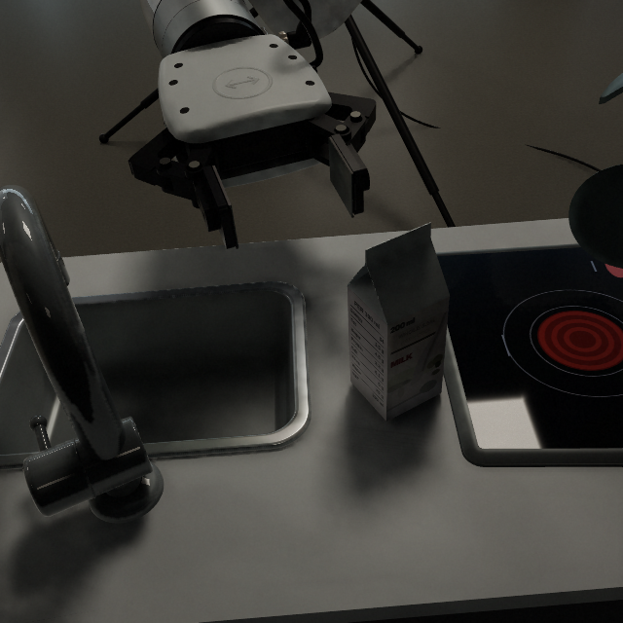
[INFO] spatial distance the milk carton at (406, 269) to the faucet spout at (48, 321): 16.6 centimeters.
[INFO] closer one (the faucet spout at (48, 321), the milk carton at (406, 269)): The faucet spout.
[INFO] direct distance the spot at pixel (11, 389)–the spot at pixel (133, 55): 182.1 centimeters.
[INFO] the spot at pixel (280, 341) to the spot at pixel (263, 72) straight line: 17.8 centimeters.
